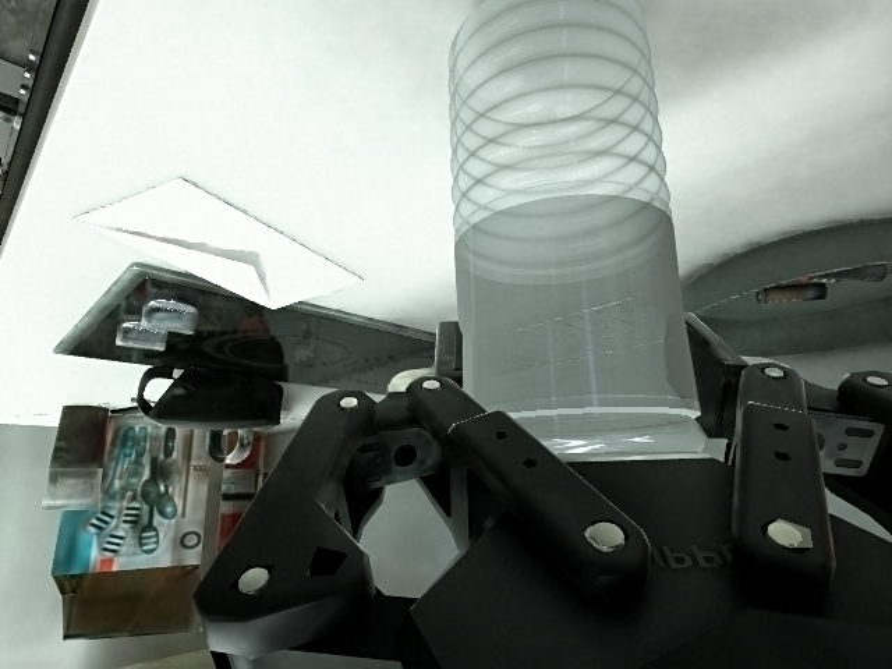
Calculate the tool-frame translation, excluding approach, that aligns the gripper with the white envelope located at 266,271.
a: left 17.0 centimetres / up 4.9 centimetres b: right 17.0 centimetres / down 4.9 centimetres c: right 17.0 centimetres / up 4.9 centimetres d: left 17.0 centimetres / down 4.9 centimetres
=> d
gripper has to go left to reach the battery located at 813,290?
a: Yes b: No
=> b
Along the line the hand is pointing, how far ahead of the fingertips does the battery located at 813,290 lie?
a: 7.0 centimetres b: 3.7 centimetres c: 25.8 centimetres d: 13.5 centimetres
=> c
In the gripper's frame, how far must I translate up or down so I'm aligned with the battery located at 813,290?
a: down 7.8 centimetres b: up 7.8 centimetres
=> a
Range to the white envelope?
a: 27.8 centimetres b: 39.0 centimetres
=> b
